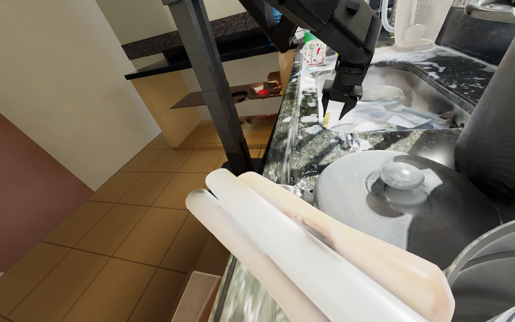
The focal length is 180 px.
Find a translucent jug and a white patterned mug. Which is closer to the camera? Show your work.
Translucent jug: at (423, 26), depth: about 61.2 cm
White patterned mug: at (314, 57), depth: about 73.9 cm
Compare the depths: 61.2 < 73.9
Closer: translucent jug
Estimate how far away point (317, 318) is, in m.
0.065
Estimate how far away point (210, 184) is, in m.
0.138
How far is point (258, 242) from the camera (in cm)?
9.0
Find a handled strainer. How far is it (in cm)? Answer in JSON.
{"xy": [381, 95], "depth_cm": 58.0}
